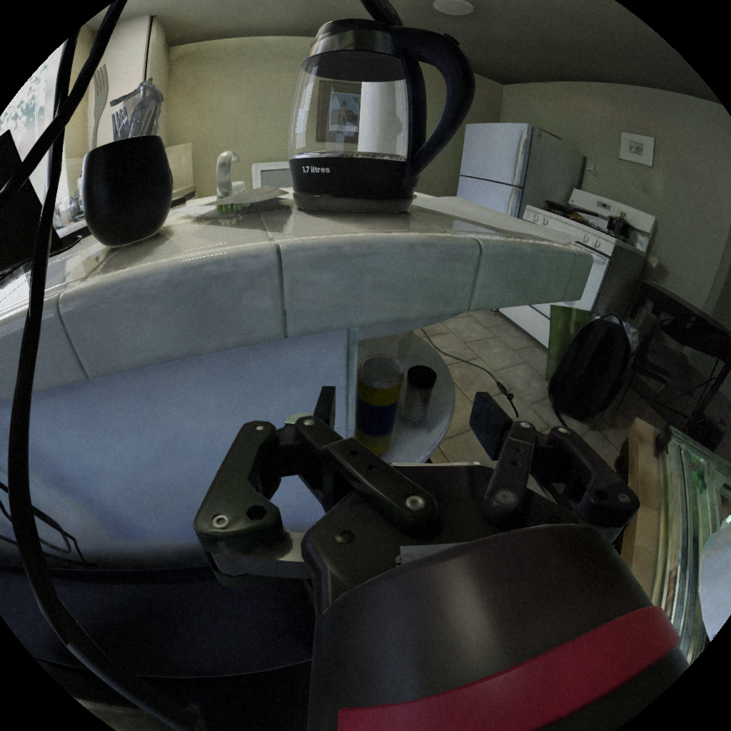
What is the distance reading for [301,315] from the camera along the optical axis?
0.643ft

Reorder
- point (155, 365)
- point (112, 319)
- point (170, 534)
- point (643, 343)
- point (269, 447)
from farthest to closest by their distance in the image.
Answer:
point (643, 343) → point (170, 534) → point (155, 365) → point (112, 319) → point (269, 447)

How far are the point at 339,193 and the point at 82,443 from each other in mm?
352

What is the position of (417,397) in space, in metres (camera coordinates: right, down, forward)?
(0.079, 0.049, 0.452)

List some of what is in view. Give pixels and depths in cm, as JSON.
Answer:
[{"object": "backpack", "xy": [591, 377], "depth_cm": 118.9}, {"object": "glass electric kettle", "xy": [355, 99], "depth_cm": 21.5}, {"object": "dark mug", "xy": [116, 180], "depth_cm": 17.3}, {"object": "yellow blue cylinder", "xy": [374, 402], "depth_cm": 36.9}, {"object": "crumpled plastic wrapper", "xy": [140, 103], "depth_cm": 16.7}, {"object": "white paper towel sheet", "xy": [201, 212], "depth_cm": 32.1}]

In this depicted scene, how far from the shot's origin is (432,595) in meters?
0.034

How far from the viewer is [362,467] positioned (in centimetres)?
8.5

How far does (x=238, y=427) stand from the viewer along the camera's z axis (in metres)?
0.245

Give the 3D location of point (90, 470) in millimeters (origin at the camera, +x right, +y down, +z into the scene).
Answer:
(-276, 105, 205)

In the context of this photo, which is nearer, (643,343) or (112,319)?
(112,319)

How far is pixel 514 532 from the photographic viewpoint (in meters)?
0.041

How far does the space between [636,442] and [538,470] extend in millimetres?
381

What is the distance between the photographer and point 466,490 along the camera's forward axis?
8.6 centimetres

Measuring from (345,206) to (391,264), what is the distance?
137mm

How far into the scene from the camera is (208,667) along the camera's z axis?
0.181 m

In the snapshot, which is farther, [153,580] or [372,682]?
[153,580]

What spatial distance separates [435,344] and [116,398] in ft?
5.846

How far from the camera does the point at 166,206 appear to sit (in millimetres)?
237
